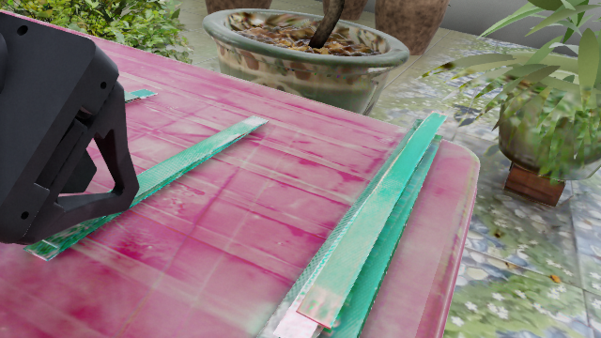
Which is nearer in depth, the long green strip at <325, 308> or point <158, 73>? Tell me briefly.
Looks like the long green strip at <325, 308>.
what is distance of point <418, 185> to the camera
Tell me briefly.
Estimated at 0.308m.
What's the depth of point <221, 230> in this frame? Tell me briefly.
Roughly 0.243m.
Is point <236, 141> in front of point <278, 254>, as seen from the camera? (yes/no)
no
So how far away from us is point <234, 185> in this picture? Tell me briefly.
I'd estimate 0.285m.
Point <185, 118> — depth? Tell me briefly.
0.362m.
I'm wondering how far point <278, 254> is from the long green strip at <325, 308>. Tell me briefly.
The distance is about 0.050m.
